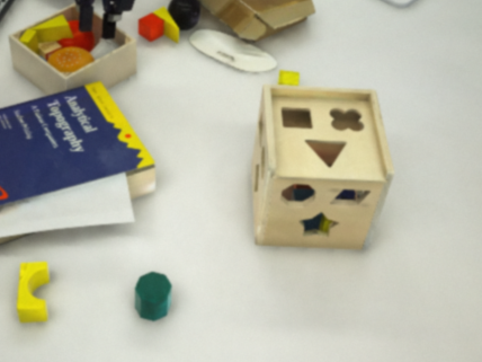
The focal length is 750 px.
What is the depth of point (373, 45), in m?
1.218
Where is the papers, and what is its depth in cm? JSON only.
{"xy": [103, 199], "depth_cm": 88.8}
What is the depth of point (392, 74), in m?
1.168
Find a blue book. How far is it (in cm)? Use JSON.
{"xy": [72, 144], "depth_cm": 95.1}
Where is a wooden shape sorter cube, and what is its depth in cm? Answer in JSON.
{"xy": [303, 149], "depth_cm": 85.7}
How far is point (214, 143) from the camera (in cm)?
103.8
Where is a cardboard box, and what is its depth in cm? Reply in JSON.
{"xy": [238, 7], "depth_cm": 118.7}
